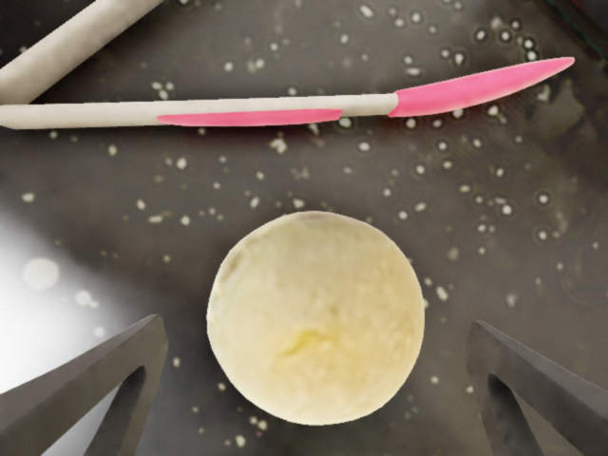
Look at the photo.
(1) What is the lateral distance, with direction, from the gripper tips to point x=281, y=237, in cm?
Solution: Best guess: 1.1 cm to the left.
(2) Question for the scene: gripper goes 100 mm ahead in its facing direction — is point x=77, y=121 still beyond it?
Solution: Nope.
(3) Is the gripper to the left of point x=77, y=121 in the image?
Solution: Nope.
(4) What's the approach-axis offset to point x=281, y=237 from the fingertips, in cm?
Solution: 1.6 cm.
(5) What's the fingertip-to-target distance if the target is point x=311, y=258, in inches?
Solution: Distance is 0.9 in.
